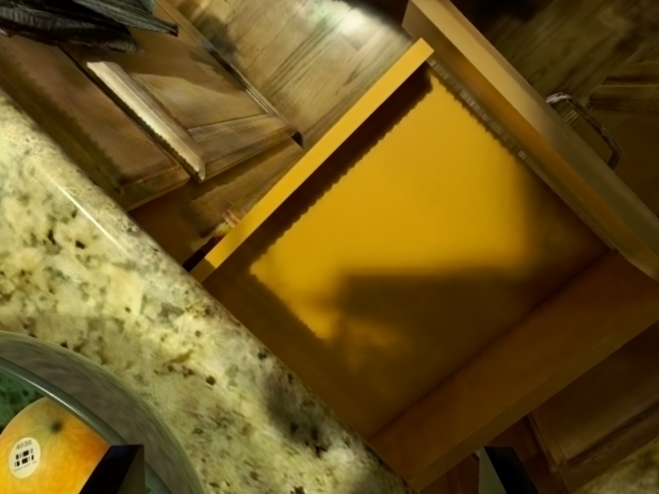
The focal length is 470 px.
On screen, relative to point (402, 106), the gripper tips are lower.
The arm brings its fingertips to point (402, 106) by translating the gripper 7.8 cm right, 10.6 cm up and 30.1 cm forward.
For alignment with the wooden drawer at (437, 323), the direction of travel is right.
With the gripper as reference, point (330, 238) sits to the right.
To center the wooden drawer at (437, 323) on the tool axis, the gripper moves 11.8 cm right and 9.7 cm down.
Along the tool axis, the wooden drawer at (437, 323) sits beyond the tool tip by 31.2 cm.
